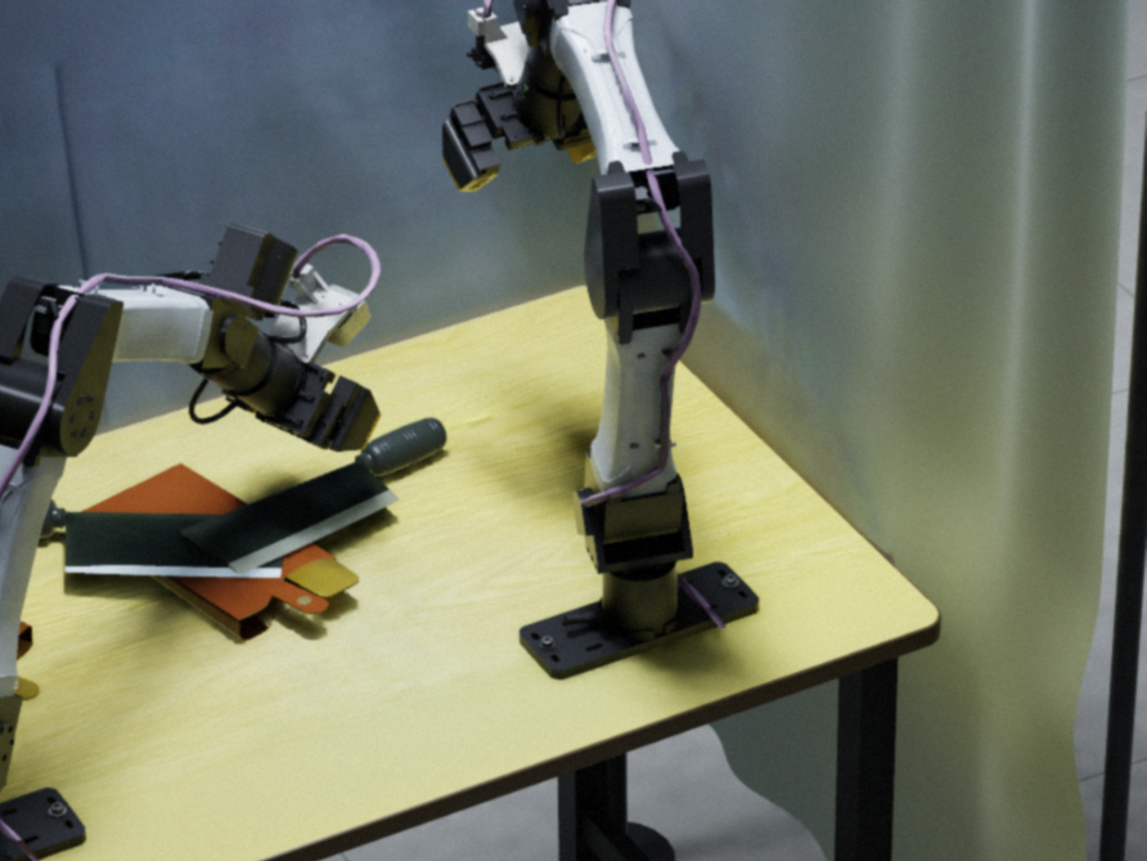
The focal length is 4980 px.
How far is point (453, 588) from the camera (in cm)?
422.6
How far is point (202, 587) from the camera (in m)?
4.199
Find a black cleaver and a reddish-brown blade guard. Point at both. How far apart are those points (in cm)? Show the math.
Black cleaver: pixel (342, 502), depth: about 429.0 cm
Reddish-brown blade guard: pixel (325, 574), depth: about 420.5 cm
Gap across the image: about 6.2 cm
Depth gap = 429.0 - 420.5 = 8.5 cm
Total distance = sqrt(gap across the image^2 + depth gap^2) = sqrt(6.2^2 + 8.5^2) = 10.5 cm
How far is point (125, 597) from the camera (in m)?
4.225
